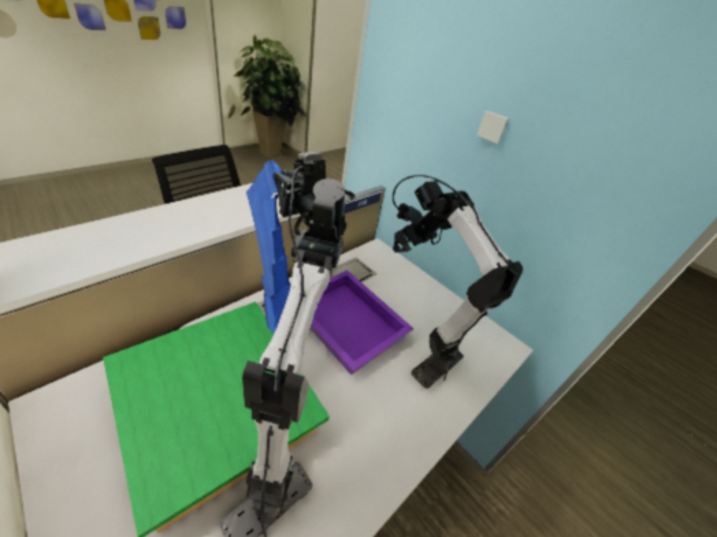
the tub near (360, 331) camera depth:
122 centimeters
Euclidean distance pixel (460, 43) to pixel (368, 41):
41 centimeters
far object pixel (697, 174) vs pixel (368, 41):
pixel (368, 41)
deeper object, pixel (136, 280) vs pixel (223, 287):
pixel (223, 287)
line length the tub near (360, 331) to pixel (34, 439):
90 centimeters
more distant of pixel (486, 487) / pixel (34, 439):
pixel (486, 487)
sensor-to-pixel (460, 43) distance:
106 centimeters
